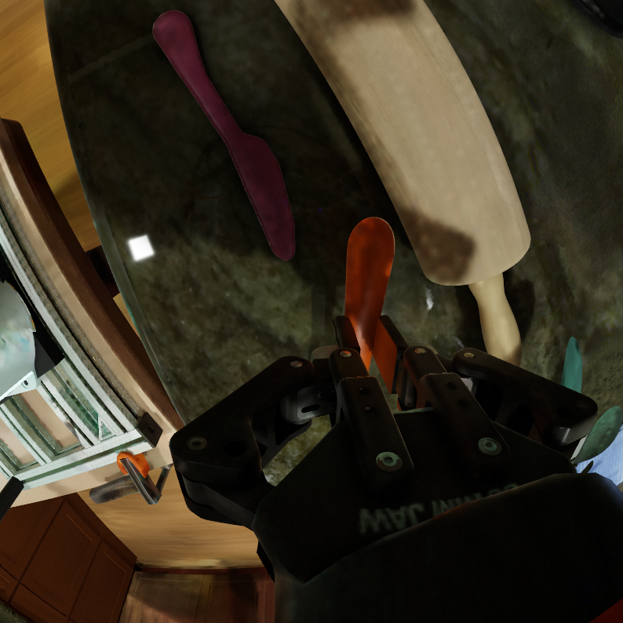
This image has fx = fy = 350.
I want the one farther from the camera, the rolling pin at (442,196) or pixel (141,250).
Pixel (141,250) is the more distant one.

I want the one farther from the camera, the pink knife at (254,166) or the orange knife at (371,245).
The pink knife is the more distant one.

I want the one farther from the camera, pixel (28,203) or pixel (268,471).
Pixel (28,203) is the more distant one.

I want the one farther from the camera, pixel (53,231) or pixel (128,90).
Pixel (53,231) is the more distant one.

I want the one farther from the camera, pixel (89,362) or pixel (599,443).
Pixel (89,362) is the more distant one.

